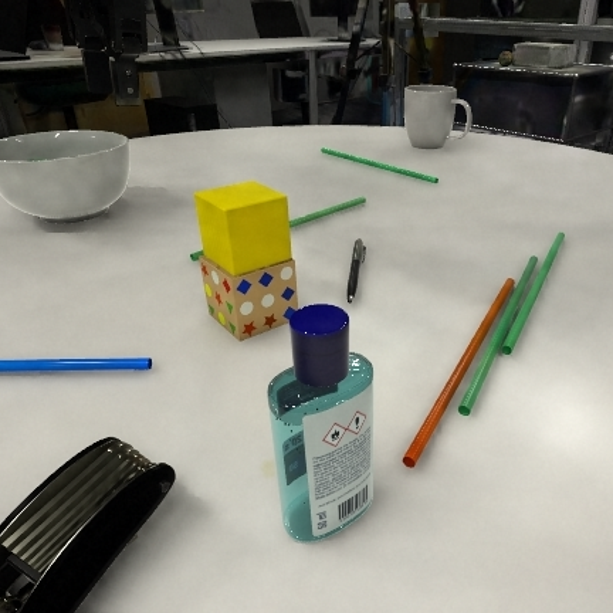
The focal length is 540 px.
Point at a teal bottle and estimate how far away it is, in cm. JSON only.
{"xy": [314, 494], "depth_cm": 24.0}
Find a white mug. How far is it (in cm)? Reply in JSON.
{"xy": [429, 122], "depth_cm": 91.4}
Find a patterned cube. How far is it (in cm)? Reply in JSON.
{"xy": [236, 302], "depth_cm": 39.2}
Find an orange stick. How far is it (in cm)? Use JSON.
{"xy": [412, 454], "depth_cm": 29.8}
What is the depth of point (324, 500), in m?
0.244
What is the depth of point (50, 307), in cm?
45.1
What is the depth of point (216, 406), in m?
0.344
